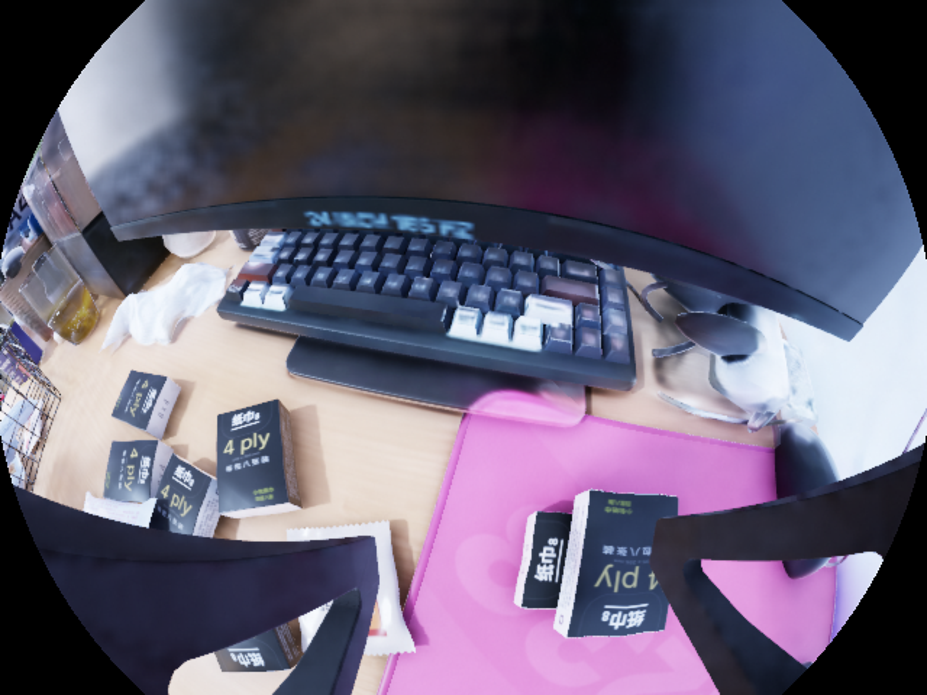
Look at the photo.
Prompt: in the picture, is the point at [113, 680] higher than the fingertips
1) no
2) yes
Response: 1

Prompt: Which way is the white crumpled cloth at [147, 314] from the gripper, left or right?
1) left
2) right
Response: 1

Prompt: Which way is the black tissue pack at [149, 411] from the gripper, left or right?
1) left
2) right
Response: 1

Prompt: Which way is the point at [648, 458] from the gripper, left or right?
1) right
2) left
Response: 1

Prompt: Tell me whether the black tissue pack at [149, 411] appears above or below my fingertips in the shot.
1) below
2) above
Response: 2

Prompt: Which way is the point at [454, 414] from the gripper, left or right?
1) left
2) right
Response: 1

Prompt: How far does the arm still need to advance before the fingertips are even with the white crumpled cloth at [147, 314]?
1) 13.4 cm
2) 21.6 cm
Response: 1

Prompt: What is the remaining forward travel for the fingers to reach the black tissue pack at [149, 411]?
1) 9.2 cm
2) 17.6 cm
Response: 1

